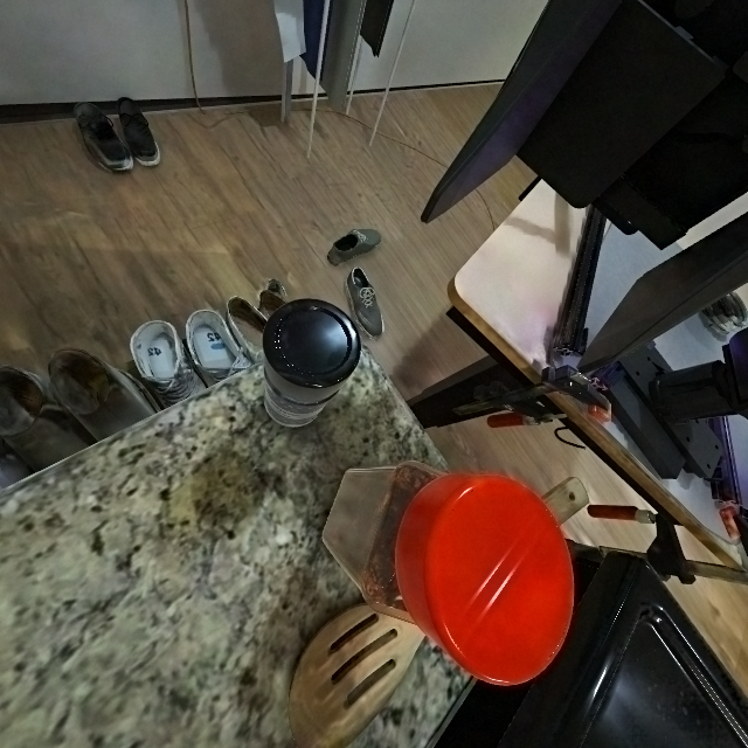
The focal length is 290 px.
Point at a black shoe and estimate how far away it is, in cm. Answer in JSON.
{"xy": [105, 136], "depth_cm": 105.5}
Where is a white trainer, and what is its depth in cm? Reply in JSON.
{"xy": [208, 357], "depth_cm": 58.6}
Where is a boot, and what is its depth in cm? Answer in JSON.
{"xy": [118, 397], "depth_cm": 42.6}
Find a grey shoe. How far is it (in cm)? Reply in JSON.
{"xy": [352, 241], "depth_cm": 130.7}
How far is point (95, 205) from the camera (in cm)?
105.0
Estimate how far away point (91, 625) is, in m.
0.16
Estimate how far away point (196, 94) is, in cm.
126.5
